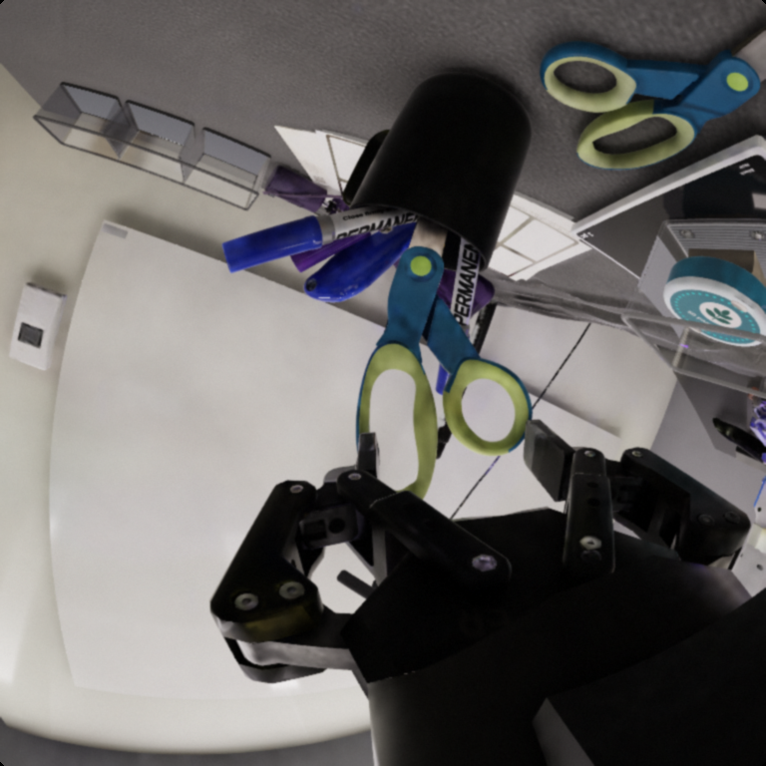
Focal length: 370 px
Before approaching the black cup at (471, 154), the arm must first move 1 cm right and 14 cm up.
Before approaching the clear divided tray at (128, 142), the arm must first move 31 cm left and 26 cm up.
Before approaching the purple umbrella at (279, 187), the arm must first move 15 cm left and 20 cm up.
Before approaching pixel (593, 186), the arm must first move 12 cm right and 15 cm up.
Before approaching pixel (664, 166), the arm must first move 13 cm right and 15 cm up.
Before approaching pixel (561, 276), the arm must first move 20 cm right and 9 cm up.
